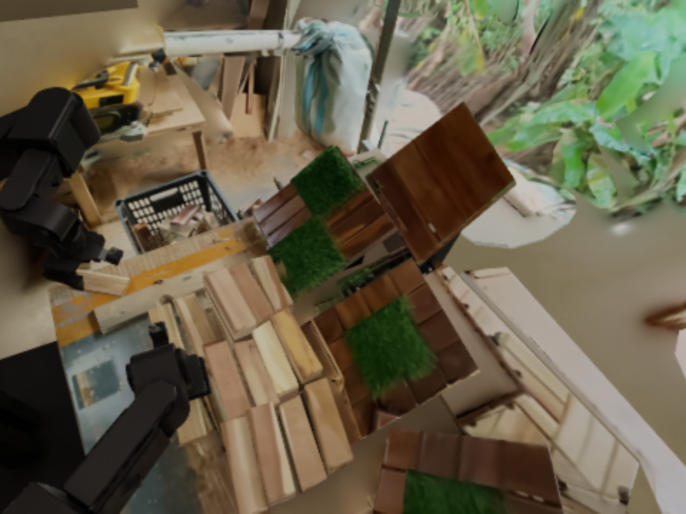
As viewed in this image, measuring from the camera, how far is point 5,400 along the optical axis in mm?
1040

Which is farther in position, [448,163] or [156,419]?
[448,163]

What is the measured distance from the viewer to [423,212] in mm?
887

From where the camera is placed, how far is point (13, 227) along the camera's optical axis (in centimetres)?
68.8

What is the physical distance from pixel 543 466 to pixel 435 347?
254mm

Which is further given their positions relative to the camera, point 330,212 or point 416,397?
point 330,212

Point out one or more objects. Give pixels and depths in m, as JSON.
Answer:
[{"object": "wooden block", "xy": [235, 310], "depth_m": 0.792}, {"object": "brown deck tile", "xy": [458, 172], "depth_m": 0.871}, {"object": "black plastic basket", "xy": [195, 184], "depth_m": 1.508}]

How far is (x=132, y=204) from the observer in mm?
1398

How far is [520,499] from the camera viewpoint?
1.904 feet

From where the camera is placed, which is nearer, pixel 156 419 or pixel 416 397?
pixel 156 419

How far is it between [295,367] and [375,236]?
338 millimetres

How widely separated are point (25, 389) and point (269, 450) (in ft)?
3.58

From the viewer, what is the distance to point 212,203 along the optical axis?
1.55 m

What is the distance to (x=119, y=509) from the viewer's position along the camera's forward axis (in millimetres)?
463

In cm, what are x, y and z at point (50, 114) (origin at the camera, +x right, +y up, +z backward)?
(-58.2, 28.3, -76.0)

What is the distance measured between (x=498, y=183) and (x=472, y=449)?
0.51 m

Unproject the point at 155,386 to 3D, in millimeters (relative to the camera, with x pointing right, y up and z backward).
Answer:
(-245, -169, -501)

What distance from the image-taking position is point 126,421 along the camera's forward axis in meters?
0.47
